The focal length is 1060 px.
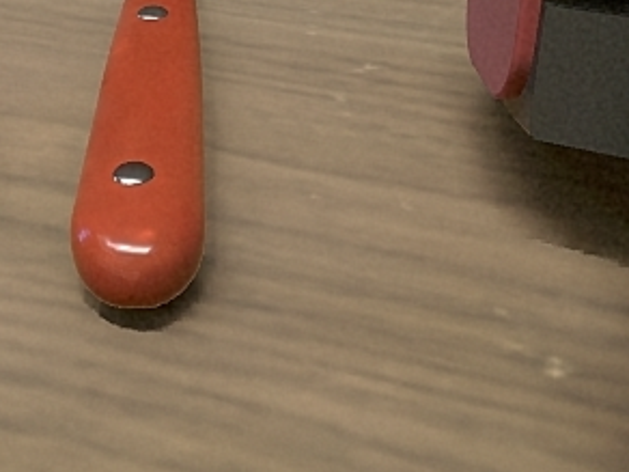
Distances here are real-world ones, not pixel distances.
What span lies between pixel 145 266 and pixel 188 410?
0.018 meters

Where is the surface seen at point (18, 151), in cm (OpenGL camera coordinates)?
(-4.6, 1.3, -15.9)

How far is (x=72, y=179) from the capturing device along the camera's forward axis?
155 millimetres

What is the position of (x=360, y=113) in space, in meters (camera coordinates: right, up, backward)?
(0.007, 0.020, -0.176)

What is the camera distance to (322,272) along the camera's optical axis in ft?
0.469

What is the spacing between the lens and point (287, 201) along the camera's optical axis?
15.5cm

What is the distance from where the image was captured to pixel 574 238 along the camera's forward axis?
15.4 centimetres

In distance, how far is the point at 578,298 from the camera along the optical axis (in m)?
0.143

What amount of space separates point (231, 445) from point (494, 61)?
2.54 inches

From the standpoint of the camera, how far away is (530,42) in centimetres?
13.8

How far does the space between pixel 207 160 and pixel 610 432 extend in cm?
6.9

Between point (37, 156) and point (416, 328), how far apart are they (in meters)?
0.064

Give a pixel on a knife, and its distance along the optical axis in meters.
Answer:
(123, 223), 0.127 meters

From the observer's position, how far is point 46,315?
131 mm

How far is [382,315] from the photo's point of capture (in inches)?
5.40
